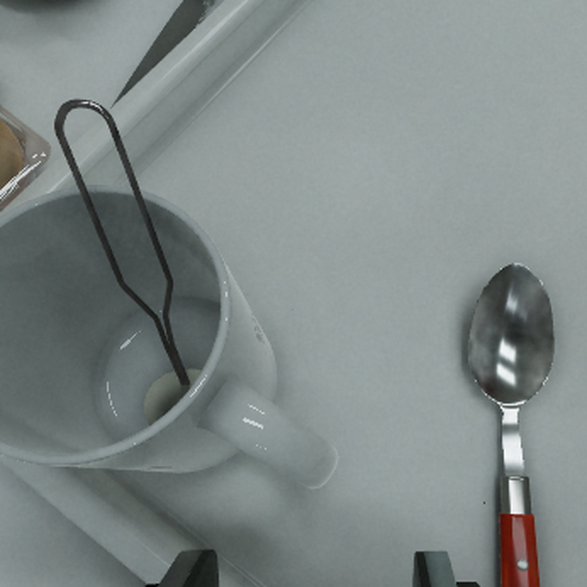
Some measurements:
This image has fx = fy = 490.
Operator: Measure the spoon at (x=503, y=326) to the surface at (x=548, y=228), straight line.
[A] 4 centimetres [B] 2 centimetres [C] 6 centimetres
Robot: [C]
Operator: Measure the small steel ladle at (x=167, y=394) to the surface at (x=27, y=29), straight line.
[A] 25 centimetres [B] 12 centimetres
Robot: [A]
Operator: Measure the surface at (x=574, y=302) to the surface at (x=24, y=564), straight line.
[A] 16 centimetres [B] 27 centimetres
Robot: [B]
Operator: Measure the surface at (x=435, y=143) to the surface at (x=418, y=290), straight line.
[A] 9 centimetres [B] 16 centimetres
Robot: [A]
Operator: Can you see whether the small steel ladle at (x=167, y=394) or the surface at (x=27, y=29) is farther from the camera?
[A] the surface at (x=27, y=29) [B] the small steel ladle at (x=167, y=394)
Robot: [A]
Operator: Camera-to-spoon at (x=503, y=326) range?
[A] 22 centimetres [B] 40 centimetres [C] 12 centimetres
Robot: [A]
